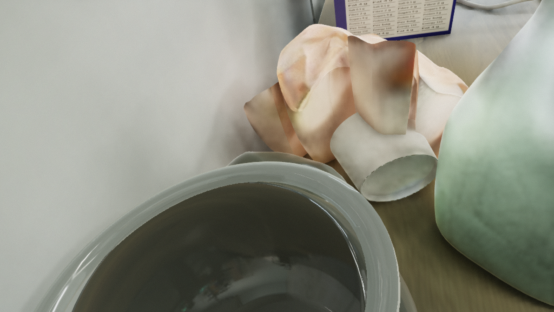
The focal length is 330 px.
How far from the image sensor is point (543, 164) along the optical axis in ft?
0.492

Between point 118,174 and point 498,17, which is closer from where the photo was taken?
point 118,174

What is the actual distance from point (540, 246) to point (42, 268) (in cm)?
24.9

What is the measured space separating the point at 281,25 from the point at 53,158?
41.1 centimetres

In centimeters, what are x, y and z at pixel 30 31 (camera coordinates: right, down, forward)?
(-11.2, -5.7, 14.9)

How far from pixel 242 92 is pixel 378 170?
0.178 metres

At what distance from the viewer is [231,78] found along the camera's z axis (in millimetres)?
338

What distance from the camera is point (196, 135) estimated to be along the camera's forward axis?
0.276m

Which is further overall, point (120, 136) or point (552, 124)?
point (120, 136)

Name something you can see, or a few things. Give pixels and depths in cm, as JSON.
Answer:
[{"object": "thin white rope", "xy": [488, 7], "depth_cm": 48.0}, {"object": "white cylinder", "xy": [370, 157], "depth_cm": 25.1}]

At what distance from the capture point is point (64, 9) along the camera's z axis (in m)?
0.165

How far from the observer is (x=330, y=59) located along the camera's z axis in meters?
0.265

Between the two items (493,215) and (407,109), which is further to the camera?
(407,109)

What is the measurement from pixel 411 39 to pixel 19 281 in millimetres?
504

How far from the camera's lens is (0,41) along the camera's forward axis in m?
0.138

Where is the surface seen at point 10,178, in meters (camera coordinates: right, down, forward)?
(-0.114, 0.010, 0.140)

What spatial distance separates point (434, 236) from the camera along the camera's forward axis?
0.252m

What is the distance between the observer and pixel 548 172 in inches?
5.90
